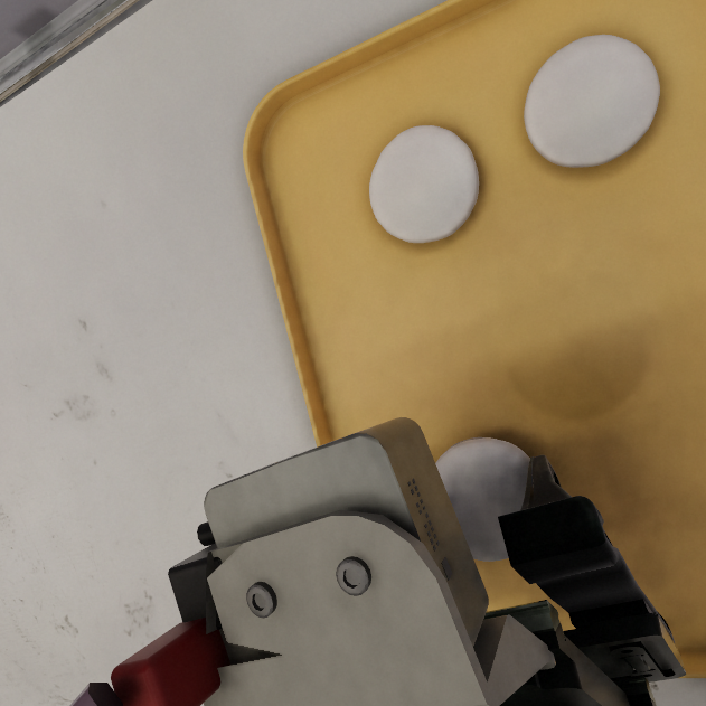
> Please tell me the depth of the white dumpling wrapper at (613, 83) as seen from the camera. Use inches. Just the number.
8.9
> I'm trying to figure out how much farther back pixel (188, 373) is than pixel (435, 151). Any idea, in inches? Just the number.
3.0
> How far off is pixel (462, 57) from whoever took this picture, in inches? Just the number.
9.9
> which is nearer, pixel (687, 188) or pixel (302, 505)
pixel (302, 505)
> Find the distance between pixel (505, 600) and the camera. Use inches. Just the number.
10.6
